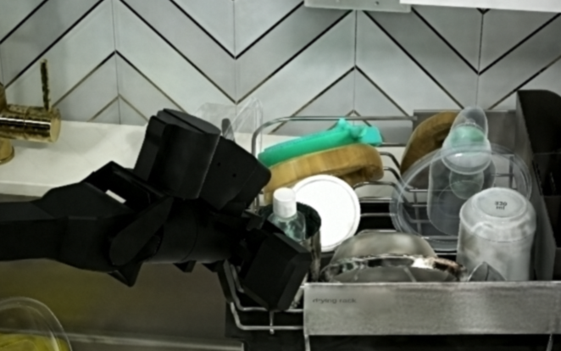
- Let me know the depth of the spot at (430, 260).
(a) 1.62 metres (b) 2.82 metres
- (a)
- Need depth of the spot at (403, 52) from the camera.
(a) 2.01 metres (b) 1.22 metres (c) 3.31 metres
- (a)
- From the camera, how far is the spot at (152, 215)?
(a) 2.82 metres (b) 1.36 metres
- (b)
- I want to know how far the spot at (8, 130) is from the camera.
(a) 2.86 metres (b) 2.01 metres
- (b)
- Identify the one closer to the camera: the spot at (402, 81) or the spot at (480, 304).
(a) the spot at (402, 81) (b) the spot at (480, 304)
- (b)
- Find the distance between the spot at (424, 13) and the camera.
(a) 0.76 metres (b) 1.22 metres (c) 1.97 metres
- (c)
- From the spot at (152, 215), how far is the spot at (403, 52)?
(a) 1.57 metres (b) 0.72 metres
- (b)
